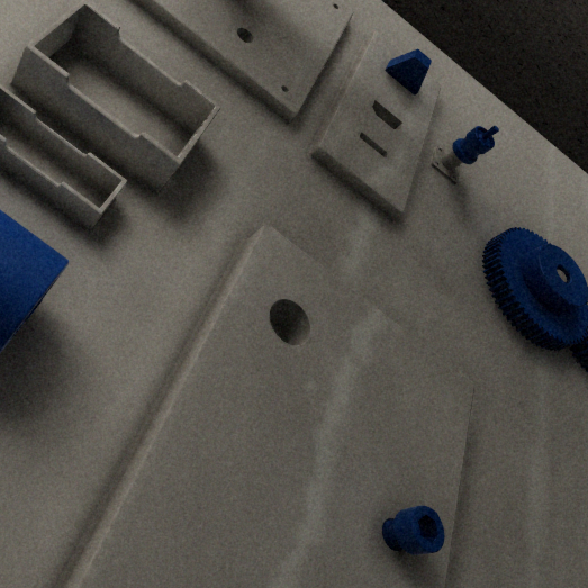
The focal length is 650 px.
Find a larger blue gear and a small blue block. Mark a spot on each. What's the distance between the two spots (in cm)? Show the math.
Larger blue gear: at (531, 288), depth ≈ 31.0 cm
Small blue block: at (419, 63), depth ≈ 33.9 cm
Difference across the image ≈ 12.2 cm
Depth difference = 33.9 - 31.0 = 2.9 cm
Distance = √(difference across the image² + depth difference²) = √(12.2² + 2.9²) = 12.5 cm
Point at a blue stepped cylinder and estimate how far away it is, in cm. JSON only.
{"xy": [475, 137], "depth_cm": 32.5}
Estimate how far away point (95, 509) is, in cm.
17.8
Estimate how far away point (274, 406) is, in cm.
20.6
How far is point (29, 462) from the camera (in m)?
0.176
